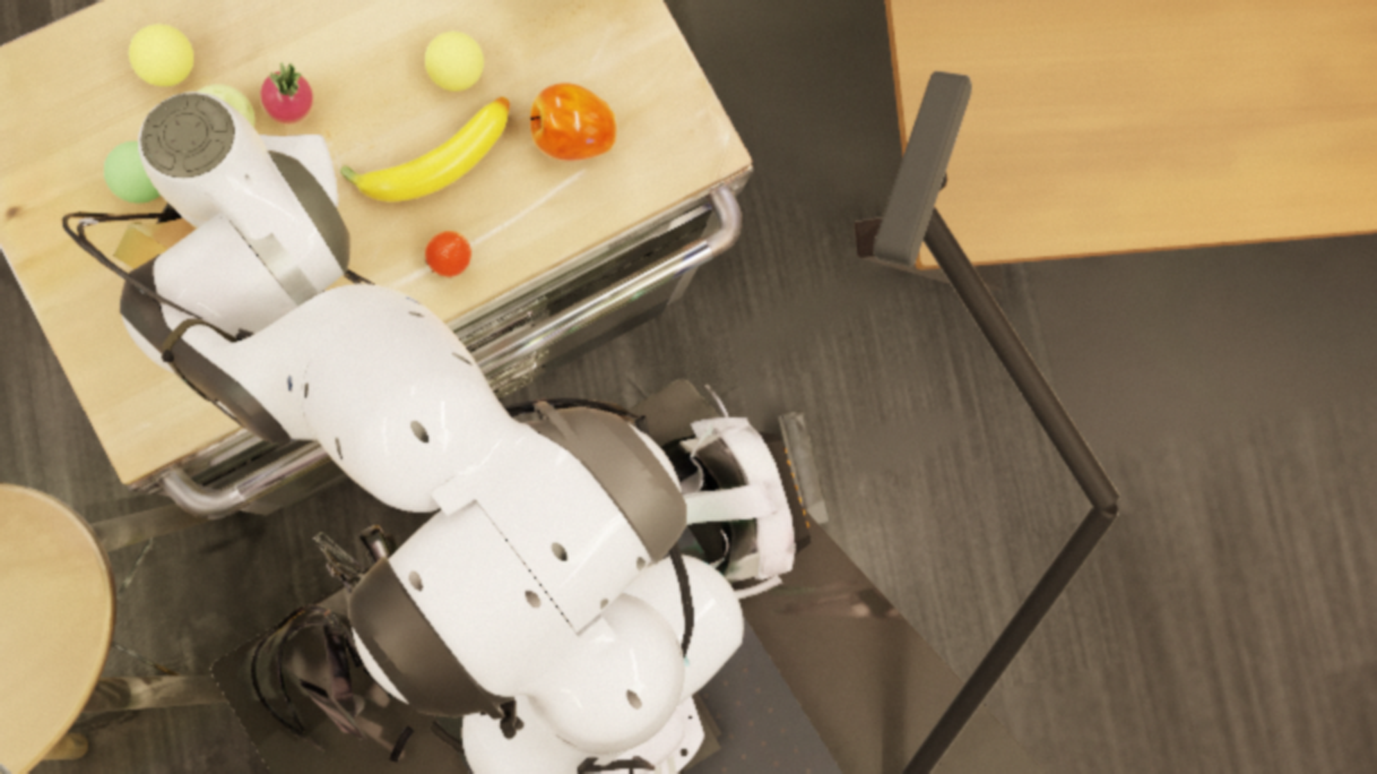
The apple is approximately 0.09 m in width.
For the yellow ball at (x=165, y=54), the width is 0.06 m.
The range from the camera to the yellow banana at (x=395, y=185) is 1.38 m.
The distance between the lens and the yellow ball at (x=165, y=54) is 1.36 m.
